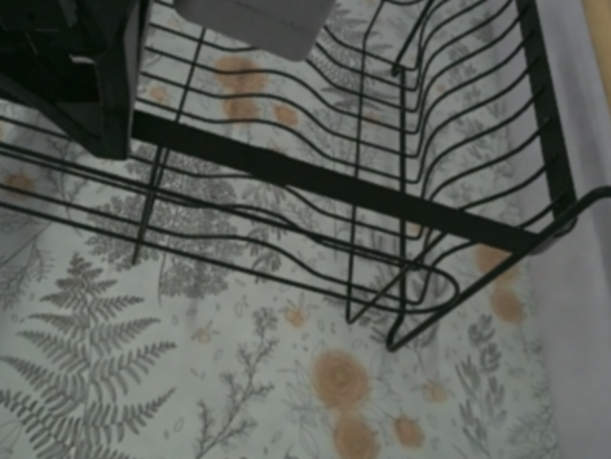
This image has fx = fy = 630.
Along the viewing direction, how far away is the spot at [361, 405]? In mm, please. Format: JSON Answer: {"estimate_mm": 405}
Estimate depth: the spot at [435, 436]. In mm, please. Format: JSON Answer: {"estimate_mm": 409}
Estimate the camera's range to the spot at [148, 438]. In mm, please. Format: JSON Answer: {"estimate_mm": 353}
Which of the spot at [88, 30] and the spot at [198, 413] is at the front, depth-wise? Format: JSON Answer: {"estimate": "spot at [88, 30]"}
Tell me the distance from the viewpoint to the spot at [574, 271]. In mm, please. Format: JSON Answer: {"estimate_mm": 461}
